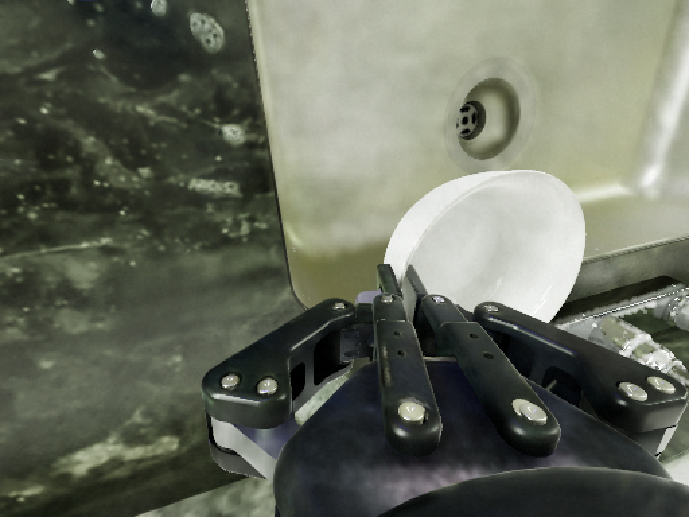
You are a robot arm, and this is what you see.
estimated depth of the spot at column 179, row 195 (cm): 16.8
distance camera to the spot at column 654, row 50 (cm): 39.4
more remote of the spot at column 454, row 160 and the spot at column 355, row 321: spot at column 454, row 160
true distance the spot at column 179, row 195 to the spot at column 654, row 50 (cm): 56.2
range to the spot at column 116, row 125 (cm): 14.9
